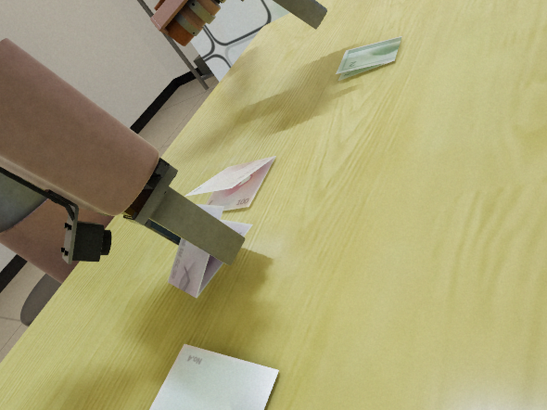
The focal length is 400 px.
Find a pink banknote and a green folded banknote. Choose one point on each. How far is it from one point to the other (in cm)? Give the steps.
Pink banknote: pixel (235, 186), depth ≈ 42.8 cm
Green folded banknote: pixel (386, 52), depth ≈ 44.7 cm
Difference in the image plane ≈ 22.4 cm
Depth difference = 44.7 - 42.8 = 1.9 cm
Straight-line distance = √(difference in the image plane² + depth difference²) = √(22.4² + 1.9²) = 22.5 cm
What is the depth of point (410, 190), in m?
0.286
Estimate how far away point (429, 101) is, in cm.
34.7
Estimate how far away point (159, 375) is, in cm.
29.7
